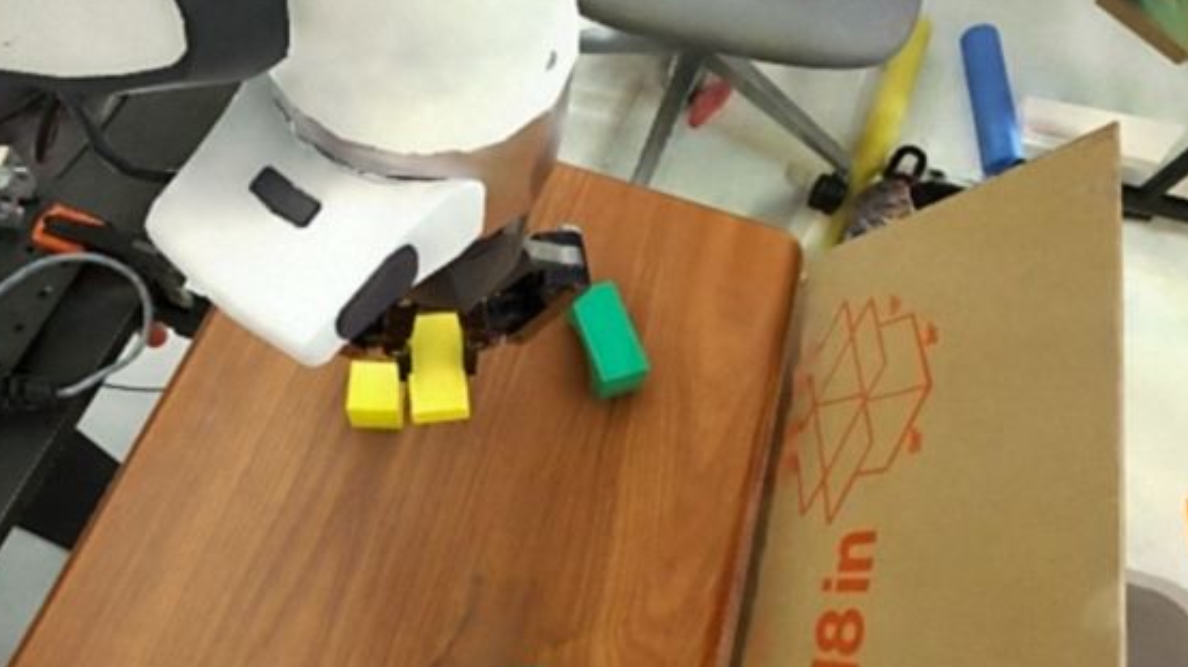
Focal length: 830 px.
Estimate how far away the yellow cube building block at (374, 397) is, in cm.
46.7
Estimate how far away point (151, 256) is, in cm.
51.1
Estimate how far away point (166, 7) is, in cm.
16.2
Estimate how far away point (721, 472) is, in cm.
48.0
